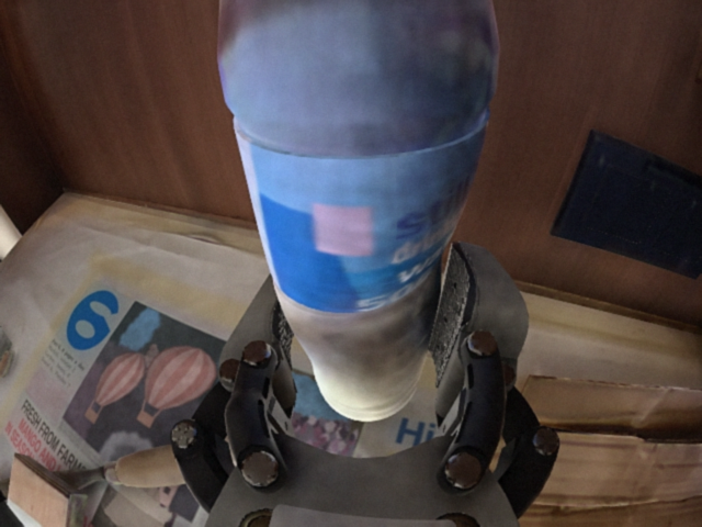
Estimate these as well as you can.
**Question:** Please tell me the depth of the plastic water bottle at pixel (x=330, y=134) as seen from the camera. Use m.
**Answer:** 0.045m

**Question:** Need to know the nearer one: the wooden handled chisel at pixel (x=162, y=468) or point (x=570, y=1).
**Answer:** Point (x=570, y=1)

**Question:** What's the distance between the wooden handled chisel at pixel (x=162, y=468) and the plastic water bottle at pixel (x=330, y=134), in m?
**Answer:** 0.191m

